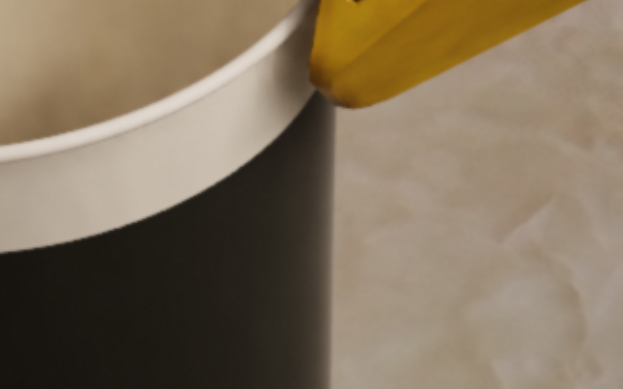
Give the depth of pixel (x=583, y=331) relative to the camera.
approx. 789 mm
How much deeper does pixel (x=469, y=360) sit in the image than pixel (x=130, y=331)?
approx. 408 mm
distance camera pixel (x=86, y=0)
approx. 433 mm
Which would the camera see as farther away: pixel (x=182, y=95) or pixel (x=544, y=144)?
pixel (x=544, y=144)
